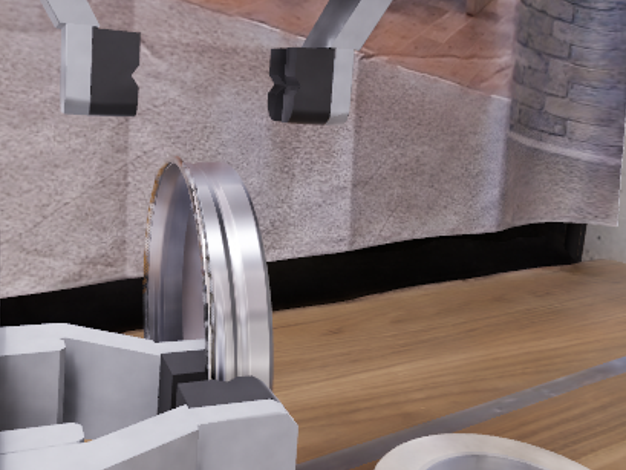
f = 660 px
| true distance point (x=55, y=449) to the jar lid seen at (x=227, y=262) | 4.8 cm |
| viewer distance to point (x=407, y=359) | 60.7 cm |
| distance camera to the jar lid seen at (x=227, y=262) | 13.1 cm |
